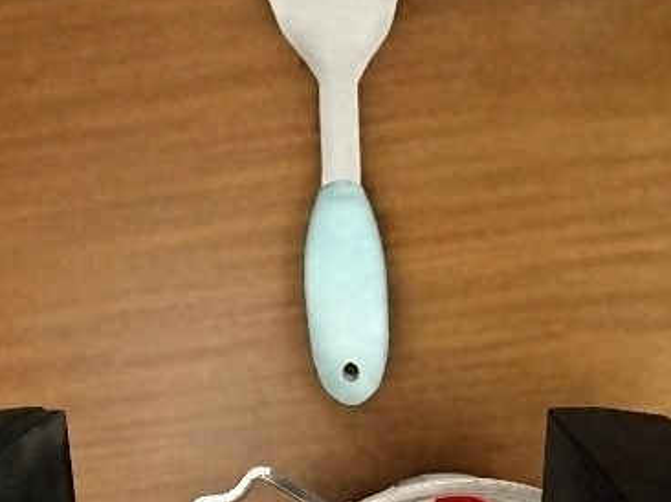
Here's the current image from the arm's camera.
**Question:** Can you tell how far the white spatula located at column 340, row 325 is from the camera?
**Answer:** About 0.148 metres

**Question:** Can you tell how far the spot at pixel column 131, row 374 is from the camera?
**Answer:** About 0.166 metres

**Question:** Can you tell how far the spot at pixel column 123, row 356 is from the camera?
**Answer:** About 0.165 metres

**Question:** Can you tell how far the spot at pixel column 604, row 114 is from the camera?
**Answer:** About 0.146 metres

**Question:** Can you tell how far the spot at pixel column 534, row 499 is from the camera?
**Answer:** About 0.126 metres

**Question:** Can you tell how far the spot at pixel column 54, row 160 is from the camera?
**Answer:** About 0.156 metres

